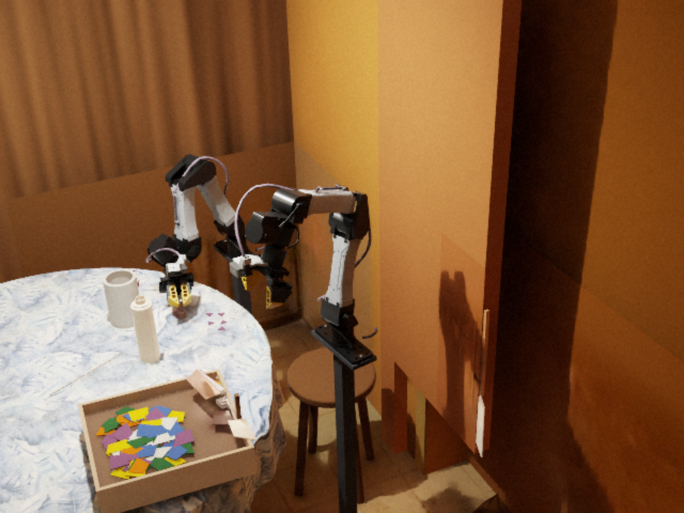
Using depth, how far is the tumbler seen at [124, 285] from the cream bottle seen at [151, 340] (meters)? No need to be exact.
0.2 metres
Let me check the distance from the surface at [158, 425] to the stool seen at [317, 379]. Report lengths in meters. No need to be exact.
0.8 metres
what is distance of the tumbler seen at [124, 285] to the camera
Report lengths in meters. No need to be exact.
2.6 metres
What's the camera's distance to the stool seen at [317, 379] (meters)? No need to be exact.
2.9 metres
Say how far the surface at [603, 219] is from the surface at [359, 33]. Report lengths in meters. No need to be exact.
1.0 metres
